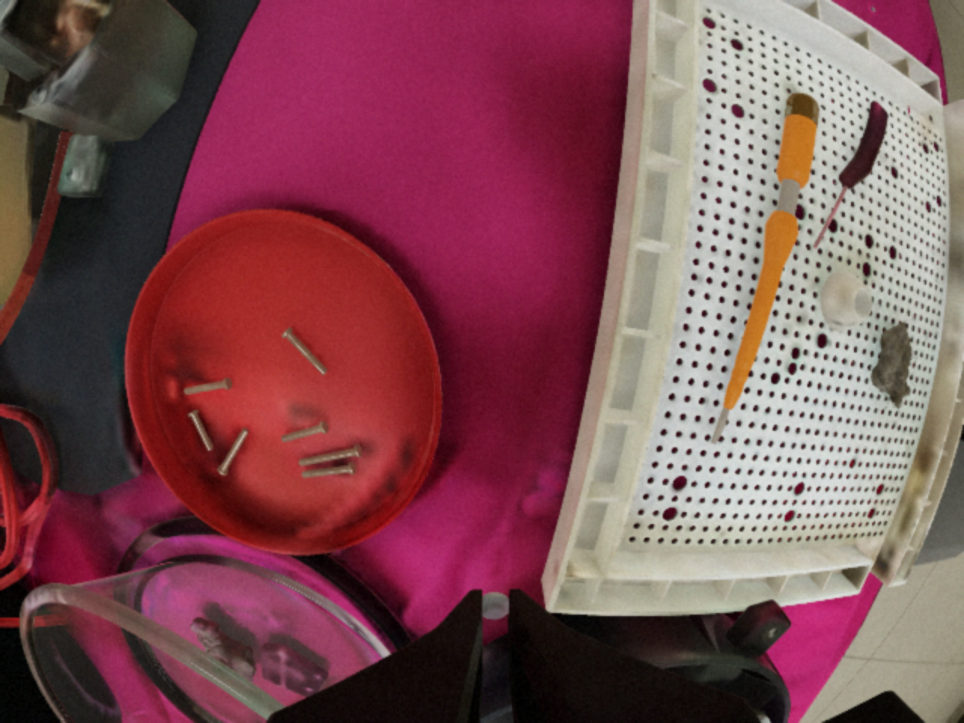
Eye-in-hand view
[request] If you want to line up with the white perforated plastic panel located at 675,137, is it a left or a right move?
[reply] Right.
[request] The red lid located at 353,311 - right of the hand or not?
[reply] No.
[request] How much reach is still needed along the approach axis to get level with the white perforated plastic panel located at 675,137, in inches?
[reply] Approximately 1.0 in.
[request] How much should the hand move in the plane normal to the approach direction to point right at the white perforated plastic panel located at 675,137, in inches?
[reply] Right 2.1 in, up 5.0 in.
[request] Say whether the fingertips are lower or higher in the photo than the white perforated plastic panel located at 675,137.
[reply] Lower.
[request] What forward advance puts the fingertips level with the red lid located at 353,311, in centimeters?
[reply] Approximately 3.1 cm.
